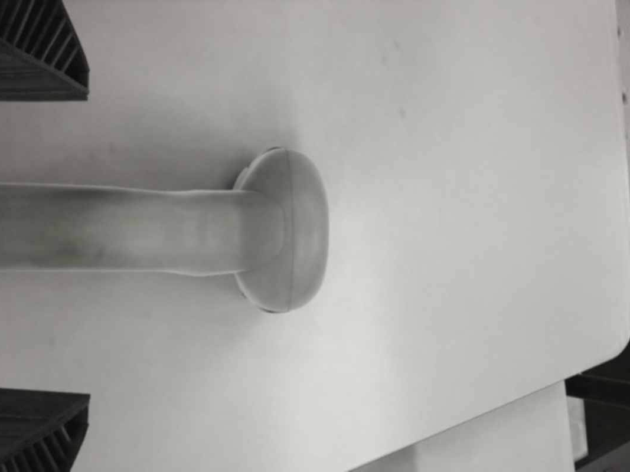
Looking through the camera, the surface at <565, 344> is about 49.6 centimeters away.
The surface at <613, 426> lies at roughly 185.2 centimeters from the camera.
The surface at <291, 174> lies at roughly 27.3 centimeters from the camera.
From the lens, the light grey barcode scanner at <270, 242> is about 26.5 centimeters away.
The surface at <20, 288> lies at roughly 29.3 centimeters from the camera.
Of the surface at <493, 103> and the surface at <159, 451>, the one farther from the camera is the surface at <493, 103>.
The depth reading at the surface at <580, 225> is 50.4 centimeters.
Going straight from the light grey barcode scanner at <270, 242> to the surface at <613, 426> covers 181.9 centimeters.
